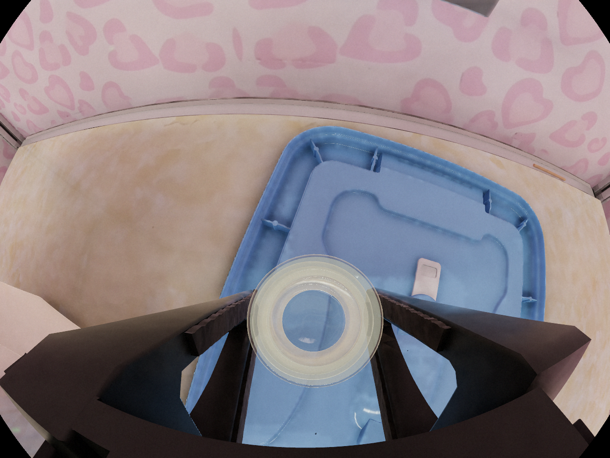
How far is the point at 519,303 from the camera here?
138mm

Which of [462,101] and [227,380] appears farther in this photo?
[462,101]

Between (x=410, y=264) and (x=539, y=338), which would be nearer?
(x=539, y=338)

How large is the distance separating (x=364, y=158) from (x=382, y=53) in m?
0.102

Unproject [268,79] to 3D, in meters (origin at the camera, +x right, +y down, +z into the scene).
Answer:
(-0.037, -0.151, 0.216)

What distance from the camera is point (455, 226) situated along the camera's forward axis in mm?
162

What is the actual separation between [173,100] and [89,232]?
0.589 feet

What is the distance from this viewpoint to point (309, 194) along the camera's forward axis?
170mm

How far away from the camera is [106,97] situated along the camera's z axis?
221 millimetres

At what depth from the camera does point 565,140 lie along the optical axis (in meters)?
0.176

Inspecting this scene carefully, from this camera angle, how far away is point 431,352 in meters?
0.128

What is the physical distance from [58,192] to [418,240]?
38.0 centimetres

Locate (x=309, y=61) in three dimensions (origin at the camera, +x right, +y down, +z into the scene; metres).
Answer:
(0.004, -0.155, 0.192)

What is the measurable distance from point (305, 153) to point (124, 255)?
0.172 m

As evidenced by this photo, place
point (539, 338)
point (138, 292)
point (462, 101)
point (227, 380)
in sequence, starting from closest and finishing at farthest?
point (539, 338) < point (227, 380) < point (138, 292) < point (462, 101)

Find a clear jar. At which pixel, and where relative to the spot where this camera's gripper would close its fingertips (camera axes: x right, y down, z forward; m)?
[330,298], offset (0.011, 0.008, 0.037)

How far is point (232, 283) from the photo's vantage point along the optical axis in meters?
0.146

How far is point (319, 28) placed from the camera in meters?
0.159
